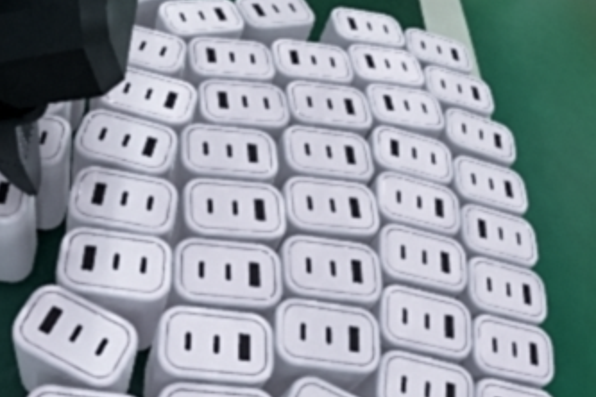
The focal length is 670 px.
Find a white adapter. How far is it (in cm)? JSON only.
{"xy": [142, 156], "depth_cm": 28.4}
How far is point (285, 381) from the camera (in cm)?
26.8
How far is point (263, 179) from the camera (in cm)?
29.4
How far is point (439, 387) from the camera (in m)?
0.26
